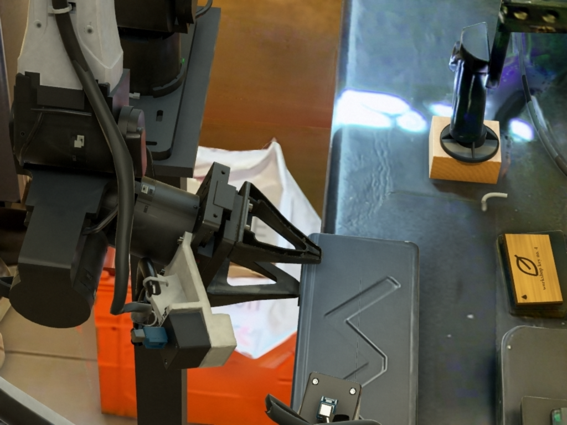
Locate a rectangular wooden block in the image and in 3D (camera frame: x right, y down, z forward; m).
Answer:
[535, 257], at (0.198, 0.035, 1.056)

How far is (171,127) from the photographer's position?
44.78 inches

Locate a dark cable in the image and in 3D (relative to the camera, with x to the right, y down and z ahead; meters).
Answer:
(524, 77), at (0.220, -0.123, 1.227)

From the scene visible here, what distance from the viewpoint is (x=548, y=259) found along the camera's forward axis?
1055 mm

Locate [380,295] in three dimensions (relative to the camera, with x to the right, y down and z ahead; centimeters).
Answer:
(7.3, 6.2, 100.8)

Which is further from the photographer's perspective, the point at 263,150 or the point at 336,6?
the point at 336,6

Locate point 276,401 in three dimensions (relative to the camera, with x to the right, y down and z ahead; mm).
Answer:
(-4, 100, 711)

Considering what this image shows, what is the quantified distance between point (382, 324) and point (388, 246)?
0.08 m

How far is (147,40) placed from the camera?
3.693 feet

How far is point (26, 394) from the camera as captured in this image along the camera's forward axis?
1.771ft

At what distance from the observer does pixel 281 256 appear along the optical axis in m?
0.97

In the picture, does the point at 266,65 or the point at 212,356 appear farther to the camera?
the point at 266,65

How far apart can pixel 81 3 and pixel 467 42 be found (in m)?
0.34

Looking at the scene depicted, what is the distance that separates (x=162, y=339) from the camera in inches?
36.13

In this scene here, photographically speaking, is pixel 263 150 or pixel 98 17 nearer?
pixel 98 17

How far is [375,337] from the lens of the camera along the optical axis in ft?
3.21

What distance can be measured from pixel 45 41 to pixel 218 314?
22.3 centimetres

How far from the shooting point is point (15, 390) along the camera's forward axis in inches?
21.05

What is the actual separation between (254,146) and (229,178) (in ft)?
0.62
